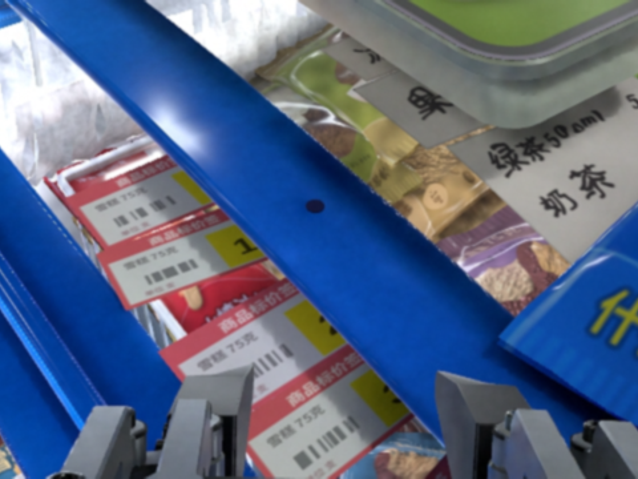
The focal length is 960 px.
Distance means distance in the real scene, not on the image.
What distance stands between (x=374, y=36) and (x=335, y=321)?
0.134m

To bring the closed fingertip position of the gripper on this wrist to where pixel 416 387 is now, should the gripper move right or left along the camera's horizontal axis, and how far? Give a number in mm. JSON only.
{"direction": "right", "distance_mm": 22}

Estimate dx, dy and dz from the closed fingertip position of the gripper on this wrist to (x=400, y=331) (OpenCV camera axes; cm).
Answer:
(1.8, -0.5, 5.2)

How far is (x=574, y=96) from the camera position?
35.2 cm

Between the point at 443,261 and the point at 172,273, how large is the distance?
0.308 feet

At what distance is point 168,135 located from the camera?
0.352m

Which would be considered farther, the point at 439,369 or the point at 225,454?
the point at 439,369

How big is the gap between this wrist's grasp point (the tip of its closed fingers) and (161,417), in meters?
0.080

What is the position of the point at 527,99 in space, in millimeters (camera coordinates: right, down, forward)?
(72, -49, 332)

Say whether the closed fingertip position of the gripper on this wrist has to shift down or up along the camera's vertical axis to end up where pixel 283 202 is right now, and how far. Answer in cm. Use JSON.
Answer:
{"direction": "up", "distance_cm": 4.5}

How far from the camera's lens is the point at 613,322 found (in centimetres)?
27.8

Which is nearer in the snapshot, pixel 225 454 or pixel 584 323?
pixel 225 454

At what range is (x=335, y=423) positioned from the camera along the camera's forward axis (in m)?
0.289

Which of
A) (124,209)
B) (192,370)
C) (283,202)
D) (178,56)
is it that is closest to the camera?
(192,370)

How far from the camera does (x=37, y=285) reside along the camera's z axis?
328mm

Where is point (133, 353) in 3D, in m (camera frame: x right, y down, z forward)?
(-0.059, 0.036, 0.307)

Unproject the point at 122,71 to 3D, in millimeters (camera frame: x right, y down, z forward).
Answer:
(-78, -67, 383)

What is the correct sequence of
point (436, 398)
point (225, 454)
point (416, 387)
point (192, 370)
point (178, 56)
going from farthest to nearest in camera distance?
point (178, 56), point (192, 370), point (416, 387), point (436, 398), point (225, 454)

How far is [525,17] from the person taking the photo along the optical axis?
328mm

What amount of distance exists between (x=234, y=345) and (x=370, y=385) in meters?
0.046

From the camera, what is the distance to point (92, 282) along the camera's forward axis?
329mm

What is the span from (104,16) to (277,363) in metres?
0.194

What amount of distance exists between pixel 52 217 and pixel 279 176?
88 mm

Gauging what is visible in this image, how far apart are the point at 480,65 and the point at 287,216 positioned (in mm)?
80

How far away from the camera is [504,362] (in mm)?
280

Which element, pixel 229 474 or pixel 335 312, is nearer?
pixel 229 474

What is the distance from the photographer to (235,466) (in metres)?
0.176
